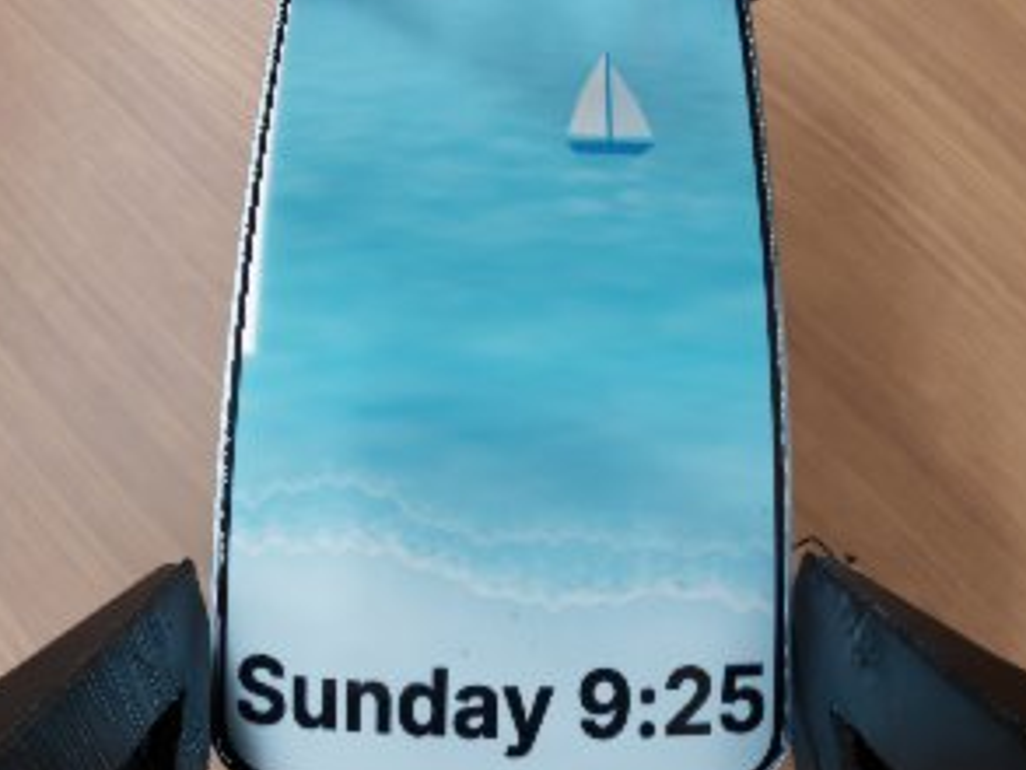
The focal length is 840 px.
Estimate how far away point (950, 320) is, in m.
0.20
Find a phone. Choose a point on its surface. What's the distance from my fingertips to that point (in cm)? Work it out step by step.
Where the fingertips would meet: at (499, 609), depth ≈ 9.8 cm
Phone: at (463, 47), depth ≈ 11.3 cm
Ahead = object depth − fingertip depth = 11.3 − 9.8 = 1.5 cm
Right of the fingertips ≈ -0.5 cm
Down from the fingertips ≈ -7.3 cm
Total distance = √(ahead² + right² + down²) = √(1.5² + (-0.5)² + (-7.3)²) = 7.5 cm
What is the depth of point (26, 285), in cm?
18.9
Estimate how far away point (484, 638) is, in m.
0.09
